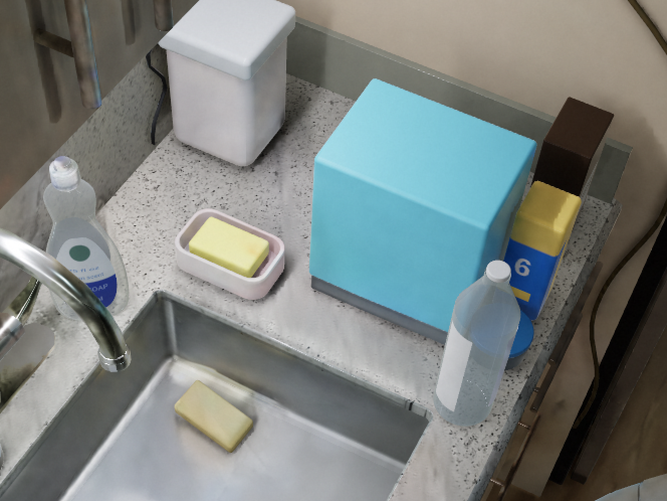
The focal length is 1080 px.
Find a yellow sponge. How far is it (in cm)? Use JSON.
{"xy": [196, 401], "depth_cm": 146.1}
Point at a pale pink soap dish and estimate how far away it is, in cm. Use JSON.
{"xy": [205, 273], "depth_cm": 138.9}
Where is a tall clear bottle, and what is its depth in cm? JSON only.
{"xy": [466, 396], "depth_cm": 126.1}
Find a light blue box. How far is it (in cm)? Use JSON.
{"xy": [401, 173], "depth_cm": 122.5}
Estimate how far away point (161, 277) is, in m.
1.406
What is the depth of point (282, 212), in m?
1.490
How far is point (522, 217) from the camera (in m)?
1.288
